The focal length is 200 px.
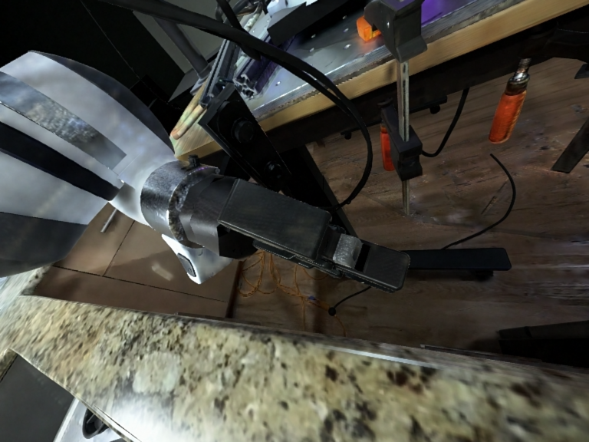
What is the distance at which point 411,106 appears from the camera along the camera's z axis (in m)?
0.233

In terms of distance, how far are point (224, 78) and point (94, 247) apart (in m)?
0.738

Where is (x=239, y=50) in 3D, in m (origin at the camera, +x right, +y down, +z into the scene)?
(-0.114, -0.355, 0.408)

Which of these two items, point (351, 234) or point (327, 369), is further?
point (351, 234)

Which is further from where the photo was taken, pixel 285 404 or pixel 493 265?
pixel 493 265

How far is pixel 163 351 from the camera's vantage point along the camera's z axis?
0.606ft

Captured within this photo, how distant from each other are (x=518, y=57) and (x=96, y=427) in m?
0.804

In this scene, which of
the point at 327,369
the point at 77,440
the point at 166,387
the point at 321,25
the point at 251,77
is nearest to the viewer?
the point at 327,369

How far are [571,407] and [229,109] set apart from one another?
0.824 feet

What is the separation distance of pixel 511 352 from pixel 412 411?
79.3 cm

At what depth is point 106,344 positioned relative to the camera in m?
0.230

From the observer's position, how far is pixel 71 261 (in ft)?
1.970

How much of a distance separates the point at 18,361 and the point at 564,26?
0.902 metres

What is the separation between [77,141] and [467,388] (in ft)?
0.923

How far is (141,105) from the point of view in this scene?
0.186m

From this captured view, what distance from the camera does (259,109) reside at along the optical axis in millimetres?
222

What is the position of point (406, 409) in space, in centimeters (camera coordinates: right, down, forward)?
(5.5, 9.2, 9.5)

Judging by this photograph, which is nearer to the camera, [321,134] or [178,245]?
[178,245]

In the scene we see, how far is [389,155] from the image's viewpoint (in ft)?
0.945

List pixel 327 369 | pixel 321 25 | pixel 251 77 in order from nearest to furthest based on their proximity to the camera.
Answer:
pixel 327 369 < pixel 251 77 < pixel 321 25

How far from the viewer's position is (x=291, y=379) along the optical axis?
124 millimetres

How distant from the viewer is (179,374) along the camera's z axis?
6.48 inches

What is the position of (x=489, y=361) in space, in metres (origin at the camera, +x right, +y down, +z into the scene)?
(0.097, 0.070, 0.097)
